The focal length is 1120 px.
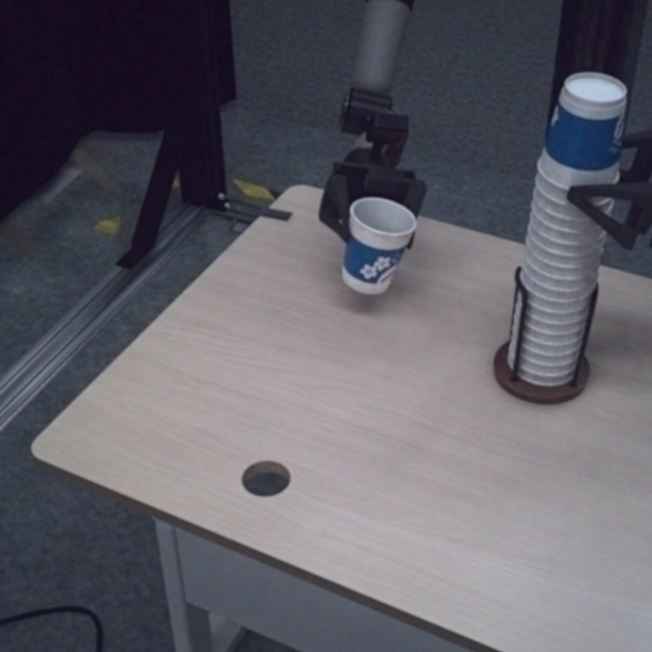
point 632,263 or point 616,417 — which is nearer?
point 616,417

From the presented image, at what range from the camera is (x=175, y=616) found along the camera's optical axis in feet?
5.15

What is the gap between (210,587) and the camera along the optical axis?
4.906ft

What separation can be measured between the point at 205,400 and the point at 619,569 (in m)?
0.47

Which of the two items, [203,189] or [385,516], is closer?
[385,516]

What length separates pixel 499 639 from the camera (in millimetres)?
999

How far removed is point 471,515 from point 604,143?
0.38m

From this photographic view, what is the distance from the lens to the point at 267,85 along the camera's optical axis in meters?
3.17

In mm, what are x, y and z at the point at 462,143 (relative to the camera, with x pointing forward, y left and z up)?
(2911, -352, 472)

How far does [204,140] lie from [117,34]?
424mm

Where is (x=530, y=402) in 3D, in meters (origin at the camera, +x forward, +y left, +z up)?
(1.235, -0.225, -0.084)

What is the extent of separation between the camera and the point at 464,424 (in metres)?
1.21

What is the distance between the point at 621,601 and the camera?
103.0 centimetres

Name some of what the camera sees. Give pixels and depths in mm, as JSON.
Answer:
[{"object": "black wire cup holder", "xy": [581, 379], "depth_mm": 1247}]

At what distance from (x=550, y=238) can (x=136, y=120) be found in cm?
195.4

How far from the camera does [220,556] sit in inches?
56.66

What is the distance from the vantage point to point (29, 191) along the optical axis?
2670 mm

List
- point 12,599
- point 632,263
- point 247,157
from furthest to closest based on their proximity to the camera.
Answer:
point 247,157, point 632,263, point 12,599
